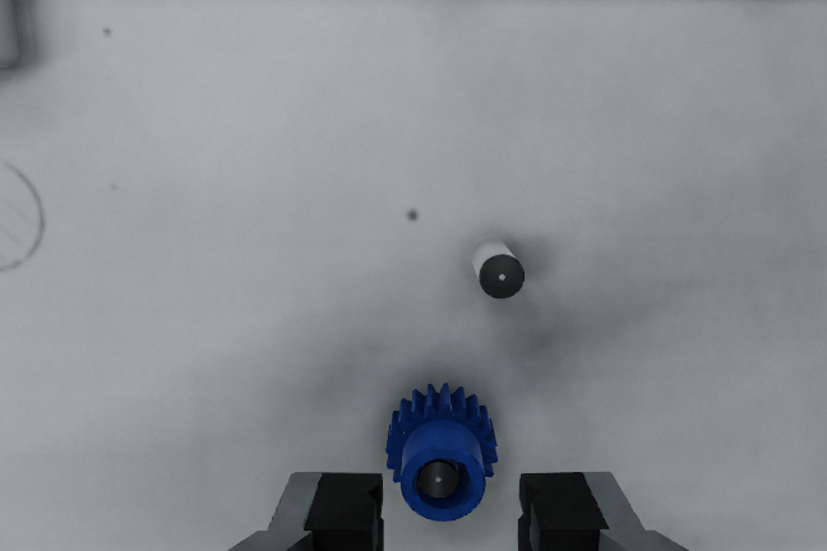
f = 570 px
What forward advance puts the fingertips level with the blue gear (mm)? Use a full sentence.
Only counting the approach direction, the blue gear is forward of the fingertip plane by 13 millimeters.
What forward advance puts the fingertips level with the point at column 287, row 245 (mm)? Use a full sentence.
Only counting the approach direction, the point at column 287, row 245 is forward of the fingertip plane by 25 millimeters.
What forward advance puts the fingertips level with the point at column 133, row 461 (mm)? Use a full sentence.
Only counting the approach direction, the point at column 133, row 461 is forward of the fingertip plane by 25 millimeters.
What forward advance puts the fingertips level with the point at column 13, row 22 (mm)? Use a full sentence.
Only counting the approach direction, the point at column 13, row 22 is forward of the fingertip plane by 23 millimeters.
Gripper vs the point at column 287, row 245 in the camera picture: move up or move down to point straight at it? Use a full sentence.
Judging by the wrist camera, the tool tip reaches alignment with the point at column 287, row 245 by moving up.
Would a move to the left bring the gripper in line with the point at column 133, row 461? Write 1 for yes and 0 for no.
1
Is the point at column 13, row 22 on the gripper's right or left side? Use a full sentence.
The point at column 13, row 22 lies to the gripper's left.
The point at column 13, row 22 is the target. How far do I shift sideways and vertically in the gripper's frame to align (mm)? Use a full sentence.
The sideways and vertical offset from the gripper's axis to the point at column 13, row 22 is 79 millimeters to the left and 82 millimeters up.
